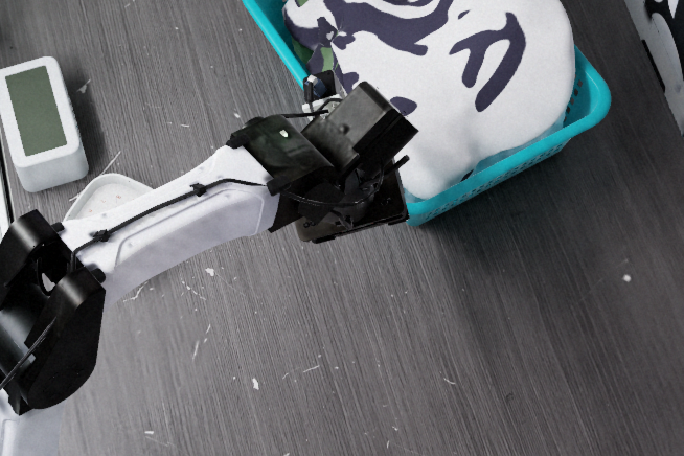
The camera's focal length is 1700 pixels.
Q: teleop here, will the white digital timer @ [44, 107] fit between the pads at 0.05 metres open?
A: No.
